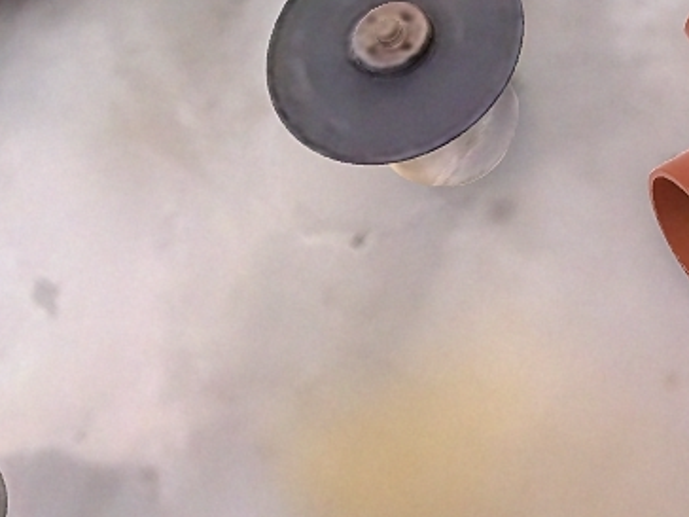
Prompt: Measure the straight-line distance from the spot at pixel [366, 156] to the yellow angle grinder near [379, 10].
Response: 60 mm

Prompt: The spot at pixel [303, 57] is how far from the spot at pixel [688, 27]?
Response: 158 mm

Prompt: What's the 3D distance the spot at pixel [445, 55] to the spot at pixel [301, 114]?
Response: 60 mm

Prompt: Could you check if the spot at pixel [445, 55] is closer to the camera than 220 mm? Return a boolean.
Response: false

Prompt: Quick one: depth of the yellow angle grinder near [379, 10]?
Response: 417 mm

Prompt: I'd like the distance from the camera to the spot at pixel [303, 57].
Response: 428 mm

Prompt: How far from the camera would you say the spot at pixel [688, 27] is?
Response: 427 mm

